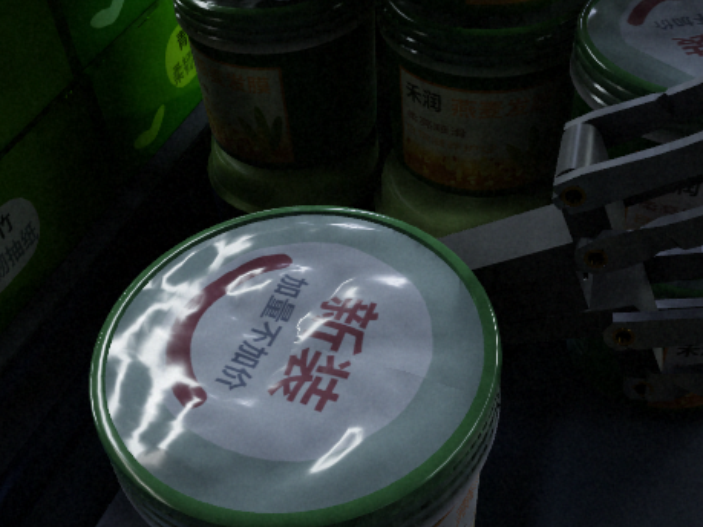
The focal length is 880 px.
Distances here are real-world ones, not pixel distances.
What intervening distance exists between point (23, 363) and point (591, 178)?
1.061 ft

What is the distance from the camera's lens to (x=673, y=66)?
1.029 feet

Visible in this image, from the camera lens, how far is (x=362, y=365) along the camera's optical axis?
20.2 cm

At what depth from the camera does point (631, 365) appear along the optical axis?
9.75 inches

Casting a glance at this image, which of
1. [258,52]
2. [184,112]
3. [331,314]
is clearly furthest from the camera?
[184,112]

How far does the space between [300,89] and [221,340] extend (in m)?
0.219

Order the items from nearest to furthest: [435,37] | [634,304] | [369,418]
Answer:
1. [369,418]
2. [634,304]
3. [435,37]

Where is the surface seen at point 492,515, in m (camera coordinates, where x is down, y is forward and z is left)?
(0.115, 0.401, -0.064)

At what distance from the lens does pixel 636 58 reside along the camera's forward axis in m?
0.318

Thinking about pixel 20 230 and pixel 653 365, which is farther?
pixel 20 230

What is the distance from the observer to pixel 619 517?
39.7cm

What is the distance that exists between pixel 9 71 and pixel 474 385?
1.055 feet

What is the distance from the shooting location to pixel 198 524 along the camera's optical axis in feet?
0.590

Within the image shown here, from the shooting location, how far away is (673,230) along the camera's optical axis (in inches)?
8.42

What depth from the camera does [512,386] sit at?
450mm

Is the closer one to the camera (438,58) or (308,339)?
(308,339)

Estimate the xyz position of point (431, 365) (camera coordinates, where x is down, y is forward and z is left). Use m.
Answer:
(0.023, 0.201, -0.018)

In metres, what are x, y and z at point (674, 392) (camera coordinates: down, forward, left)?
(0.036, 0.244, -0.089)

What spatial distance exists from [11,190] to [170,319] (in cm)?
26.1

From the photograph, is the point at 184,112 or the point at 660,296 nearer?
the point at 660,296

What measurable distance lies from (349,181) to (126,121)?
0.155m

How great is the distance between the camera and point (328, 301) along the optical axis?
0.715ft

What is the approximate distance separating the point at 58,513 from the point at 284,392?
28.2cm
